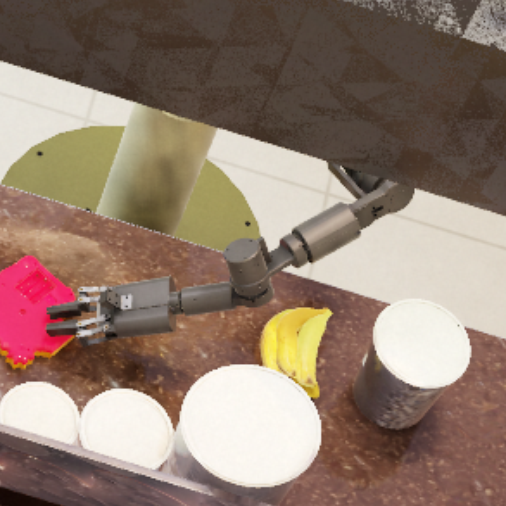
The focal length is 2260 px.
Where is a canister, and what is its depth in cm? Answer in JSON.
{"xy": [389, 406], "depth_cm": 373.4}
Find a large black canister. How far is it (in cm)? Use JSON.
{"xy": [261, 408], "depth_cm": 350.0}
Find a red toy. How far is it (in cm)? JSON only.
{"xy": [11, 315], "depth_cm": 374.6}
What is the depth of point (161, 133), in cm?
398.5
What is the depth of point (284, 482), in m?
3.438
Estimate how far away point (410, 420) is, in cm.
377.4
